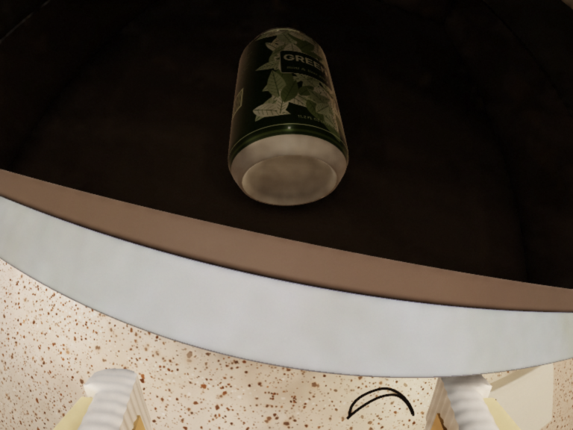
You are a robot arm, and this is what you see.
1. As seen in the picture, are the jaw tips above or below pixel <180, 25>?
below
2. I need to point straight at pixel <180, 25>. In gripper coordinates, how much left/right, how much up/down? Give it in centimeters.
left: 13.2, then up: 29.3
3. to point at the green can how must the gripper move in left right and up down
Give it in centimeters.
right: 0.7, then up: 9.8
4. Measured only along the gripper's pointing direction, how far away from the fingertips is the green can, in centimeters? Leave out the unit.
3.6
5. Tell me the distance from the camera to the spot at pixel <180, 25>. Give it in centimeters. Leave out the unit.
26.6
